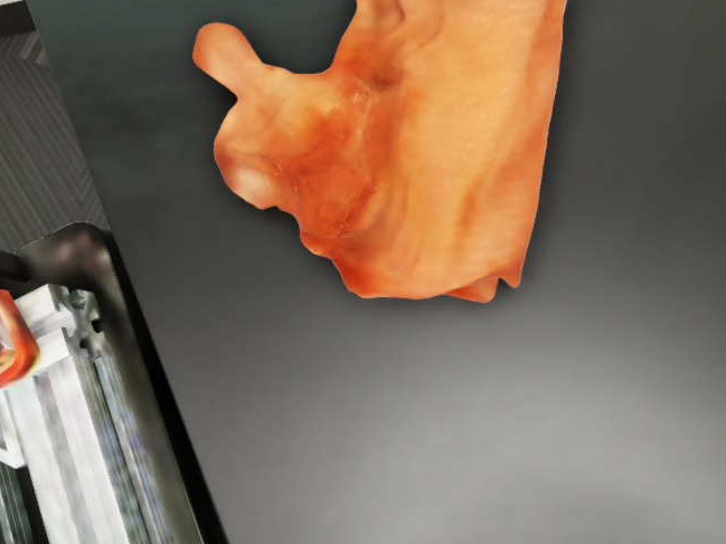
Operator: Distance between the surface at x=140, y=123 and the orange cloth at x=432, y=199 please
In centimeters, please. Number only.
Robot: 15.6
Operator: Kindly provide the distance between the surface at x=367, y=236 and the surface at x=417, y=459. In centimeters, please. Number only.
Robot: 9.4
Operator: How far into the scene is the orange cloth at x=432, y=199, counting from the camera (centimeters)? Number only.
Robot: 23.1
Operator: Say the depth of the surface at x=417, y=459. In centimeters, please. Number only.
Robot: 24.2
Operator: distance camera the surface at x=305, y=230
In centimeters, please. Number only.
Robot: 24.2
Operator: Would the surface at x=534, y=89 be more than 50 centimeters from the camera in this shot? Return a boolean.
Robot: False
